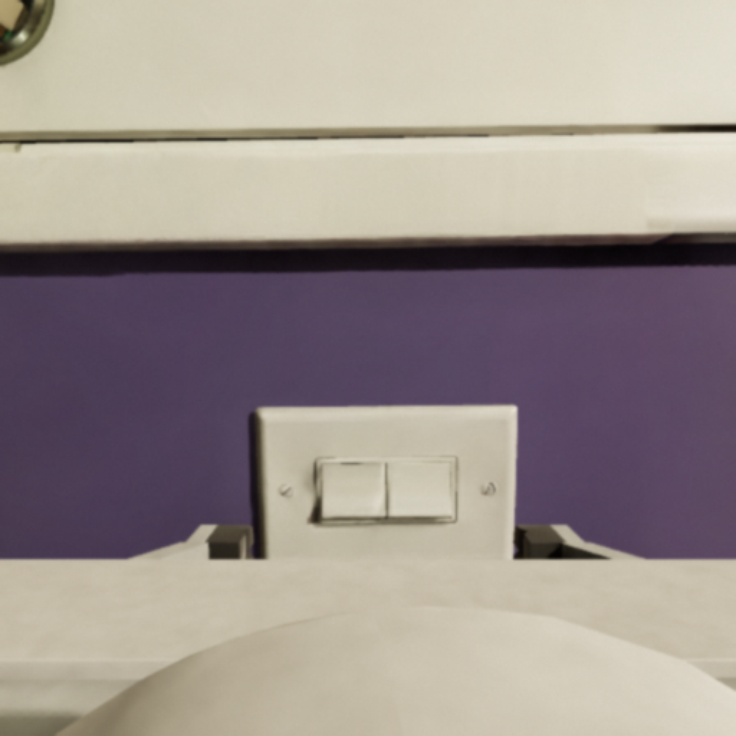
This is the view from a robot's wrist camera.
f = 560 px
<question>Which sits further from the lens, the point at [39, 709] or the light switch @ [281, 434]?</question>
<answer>I'd go with the light switch @ [281, 434].</answer>
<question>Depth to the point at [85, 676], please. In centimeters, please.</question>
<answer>The point at [85, 676] sits about 8 cm away.</answer>
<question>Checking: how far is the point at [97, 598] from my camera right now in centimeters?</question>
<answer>10 cm from the camera.</answer>
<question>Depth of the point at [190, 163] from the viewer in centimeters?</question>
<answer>The depth is 24 cm.</answer>
